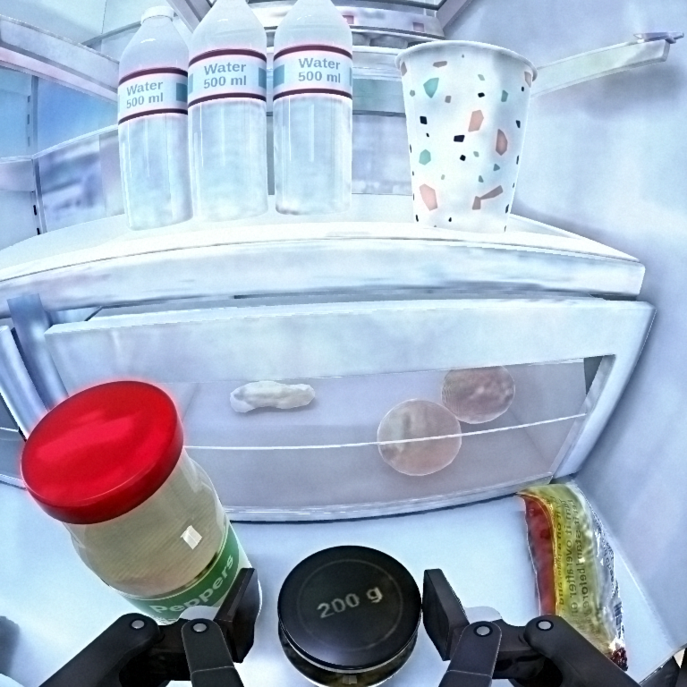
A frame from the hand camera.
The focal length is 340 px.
[request] Say which is more distant from the camera: the spot at pixel column 171, row 139 or the paper cup seen at column 472, row 129. Reply in plain English.
[reply] the spot at pixel column 171, row 139
[request] Next, the distance between the water bottle seen at column 233, row 144 and the spot at pixel column 81, row 440. Reply in plain English.
[reply] Approximately 20.7 centimetres.
[request] So how far away from us is the water bottle seen at column 233, row 144 in this picture? Reply in plain English.
[reply] The depth is 20.1 centimetres.
[request] Of the spot at pixel column 89, row 345 and the spot at pixel column 81, row 440, is the latter farther from the camera? (yes/no)
[reply] No
